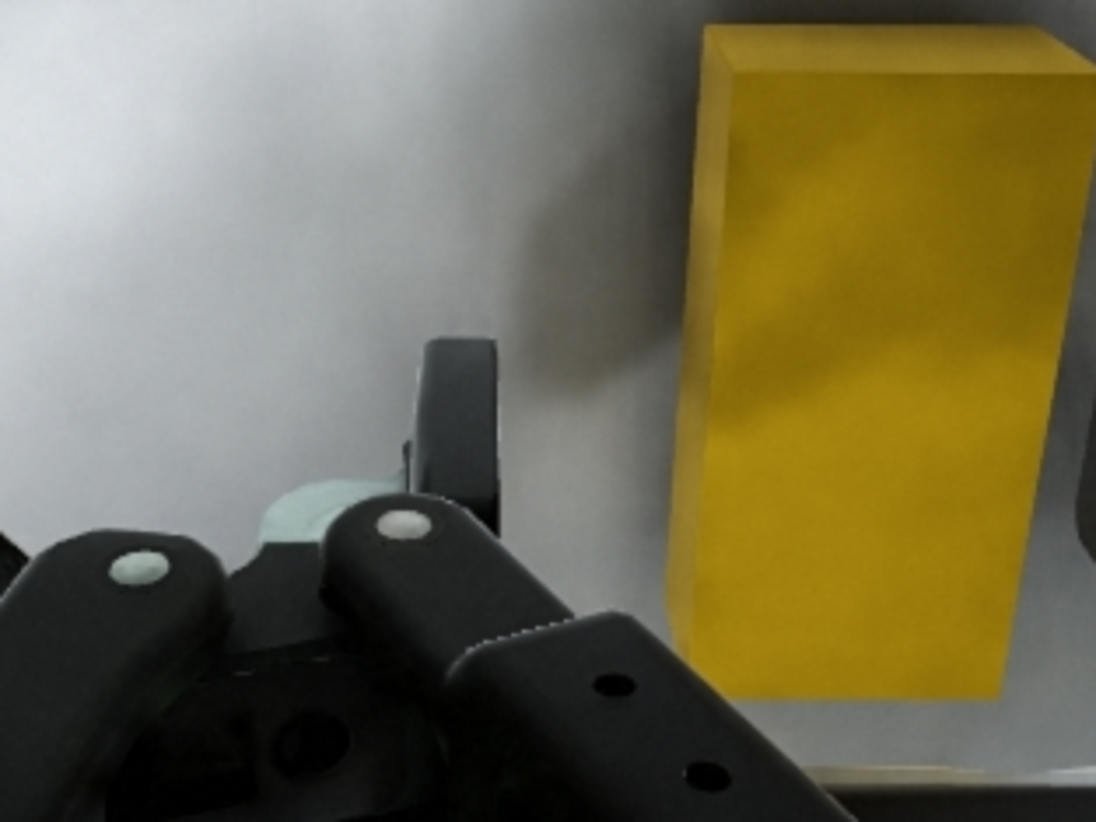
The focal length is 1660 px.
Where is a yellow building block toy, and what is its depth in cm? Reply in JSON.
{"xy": [964, 162], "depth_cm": 14.4}
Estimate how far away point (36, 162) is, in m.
0.17
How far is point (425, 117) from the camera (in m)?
0.17
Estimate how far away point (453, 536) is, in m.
0.12
